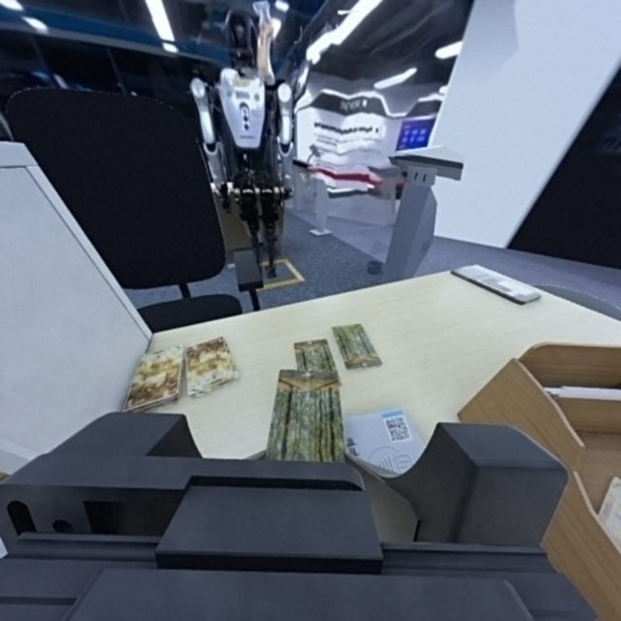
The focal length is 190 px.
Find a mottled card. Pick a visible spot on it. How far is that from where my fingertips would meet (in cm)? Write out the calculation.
Where the fingertips would meet: at (304, 456), depth: about 13.4 cm
Mottled card: at (162, 373), depth: about 24.9 cm
Forward = object depth - fingertip depth = 24.9 - 13.4 = 11.5 cm
Right of the fingertips: about -18.6 cm
Down from the fingertips: about -2.1 cm
Distance = sqrt(forward^2 + right^2 + down^2) = sqrt(11.5^2 + (-18.6)^2 + (-2.1)^2) = 22.0 cm
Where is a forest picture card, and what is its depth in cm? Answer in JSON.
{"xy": [359, 346], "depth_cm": 29.5}
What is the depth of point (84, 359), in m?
0.188
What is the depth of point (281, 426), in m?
0.141
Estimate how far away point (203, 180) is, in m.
0.678
